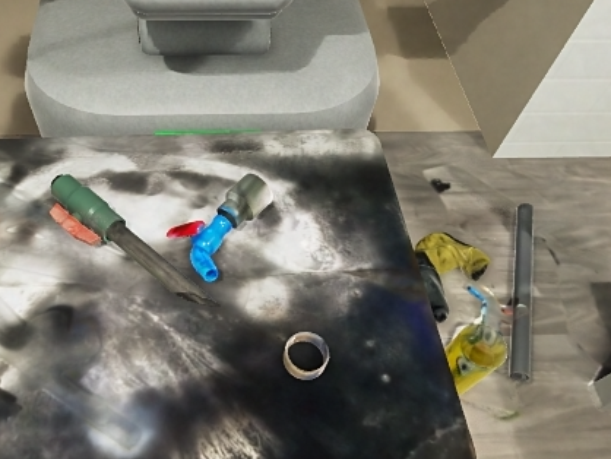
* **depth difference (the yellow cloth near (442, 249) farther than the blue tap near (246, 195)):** 367 mm
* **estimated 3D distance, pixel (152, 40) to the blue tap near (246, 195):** 328 mm
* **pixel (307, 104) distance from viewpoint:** 787 mm
